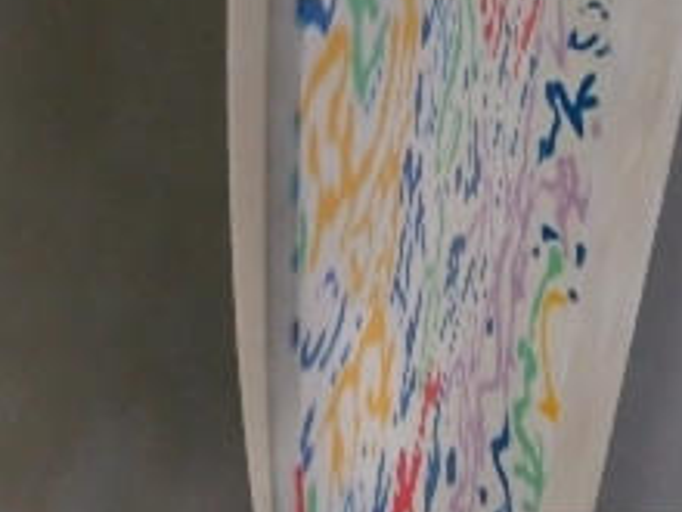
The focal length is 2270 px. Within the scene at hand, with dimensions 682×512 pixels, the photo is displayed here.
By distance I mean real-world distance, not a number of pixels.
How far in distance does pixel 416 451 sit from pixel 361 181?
0.214 feet

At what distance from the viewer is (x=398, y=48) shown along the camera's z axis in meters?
0.221

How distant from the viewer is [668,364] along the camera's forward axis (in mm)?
492

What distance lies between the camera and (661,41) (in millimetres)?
432

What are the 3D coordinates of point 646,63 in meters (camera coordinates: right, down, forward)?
(0.057, -0.036, 0.425)

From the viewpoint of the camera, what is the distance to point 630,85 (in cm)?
41.8

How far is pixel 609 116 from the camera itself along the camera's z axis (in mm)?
409

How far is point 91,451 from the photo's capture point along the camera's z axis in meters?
0.251

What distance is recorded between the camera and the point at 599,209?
1.362 feet

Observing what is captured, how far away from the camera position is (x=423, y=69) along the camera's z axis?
23.8cm

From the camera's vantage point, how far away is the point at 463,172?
27.9 centimetres

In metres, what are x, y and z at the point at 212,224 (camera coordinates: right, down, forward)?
(-0.015, -0.004, 0.268)

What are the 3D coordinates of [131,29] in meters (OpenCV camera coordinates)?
(-0.022, -0.024, 0.241)
